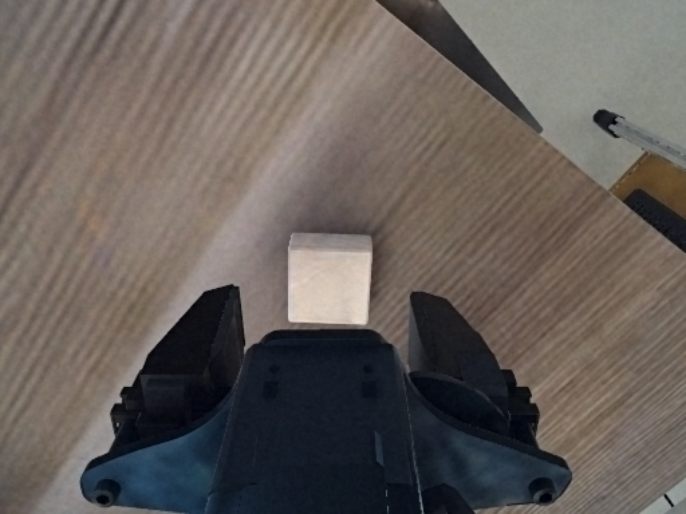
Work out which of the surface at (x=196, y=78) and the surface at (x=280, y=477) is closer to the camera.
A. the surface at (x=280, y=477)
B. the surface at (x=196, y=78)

A

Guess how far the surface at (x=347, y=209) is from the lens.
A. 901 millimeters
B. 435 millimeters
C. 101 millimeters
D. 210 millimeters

D

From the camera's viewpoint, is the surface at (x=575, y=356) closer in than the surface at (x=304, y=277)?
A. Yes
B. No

B

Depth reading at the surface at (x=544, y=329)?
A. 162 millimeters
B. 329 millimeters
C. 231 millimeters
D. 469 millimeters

C

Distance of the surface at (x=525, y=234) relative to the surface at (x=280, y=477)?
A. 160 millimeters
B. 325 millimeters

A

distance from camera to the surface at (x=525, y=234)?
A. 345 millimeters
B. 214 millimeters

B

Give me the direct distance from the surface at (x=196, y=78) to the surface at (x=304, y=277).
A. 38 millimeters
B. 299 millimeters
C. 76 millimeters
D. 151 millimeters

C

